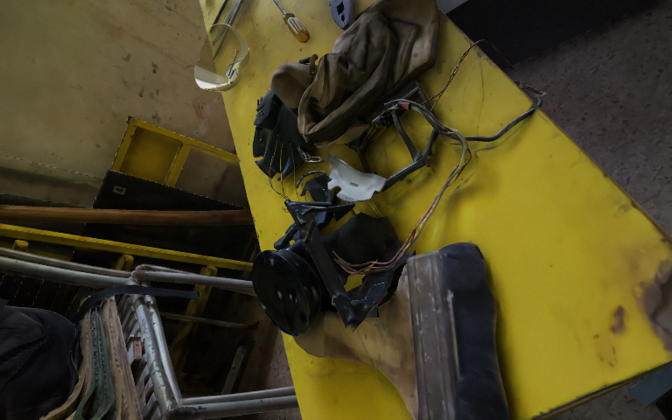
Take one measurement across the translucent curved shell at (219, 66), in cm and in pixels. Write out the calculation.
True span ≈ 10.5 cm
Endpoints: (210, 90), (235, 30)
Apparent span = sqrt((235 - 210)^2 + (90 - 30)^2) = 65 px
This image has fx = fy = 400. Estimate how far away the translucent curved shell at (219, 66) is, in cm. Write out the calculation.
Distance from the camera = focal length * true span / apparent span = 400 * 10.5 / 65 = 64.6 cm
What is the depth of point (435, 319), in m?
0.28
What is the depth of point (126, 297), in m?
0.92
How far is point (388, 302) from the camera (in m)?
0.31
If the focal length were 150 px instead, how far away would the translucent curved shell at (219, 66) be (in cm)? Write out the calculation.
Distance from the camera = focal length * true span / apparent span = 150 * 10.5 / 65 = 24.2 cm
